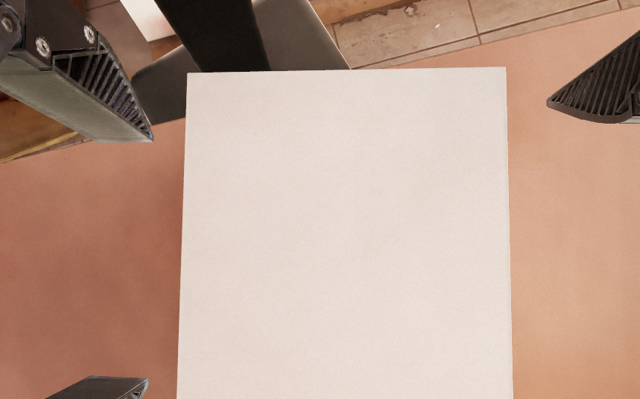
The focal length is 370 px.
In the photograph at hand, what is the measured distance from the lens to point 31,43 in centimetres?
10.0

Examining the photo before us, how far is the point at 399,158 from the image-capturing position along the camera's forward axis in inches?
6.84

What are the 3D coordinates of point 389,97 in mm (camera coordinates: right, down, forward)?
(32, -46, 179)

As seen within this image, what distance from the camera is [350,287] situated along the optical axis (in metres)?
0.164

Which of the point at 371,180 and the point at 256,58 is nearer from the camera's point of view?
the point at 371,180

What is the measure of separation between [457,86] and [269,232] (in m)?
0.108

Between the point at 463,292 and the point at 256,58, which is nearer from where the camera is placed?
the point at 463,292

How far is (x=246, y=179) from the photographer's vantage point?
0.569 ft

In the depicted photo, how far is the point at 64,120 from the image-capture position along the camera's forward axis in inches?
5.62

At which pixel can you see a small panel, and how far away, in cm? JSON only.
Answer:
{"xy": [403, 385], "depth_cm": 15.7}

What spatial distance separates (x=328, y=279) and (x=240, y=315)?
4.3cm

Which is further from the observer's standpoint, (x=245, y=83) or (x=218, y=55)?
(x=218, y=55)

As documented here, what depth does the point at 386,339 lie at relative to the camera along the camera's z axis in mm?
160

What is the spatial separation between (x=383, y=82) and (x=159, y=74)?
1.070m

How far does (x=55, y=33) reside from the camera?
10.9cm

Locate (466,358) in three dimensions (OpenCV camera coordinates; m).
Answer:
(0.063, 0.069, 0.159)

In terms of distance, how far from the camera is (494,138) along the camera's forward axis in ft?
0.573

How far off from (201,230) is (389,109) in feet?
0.337
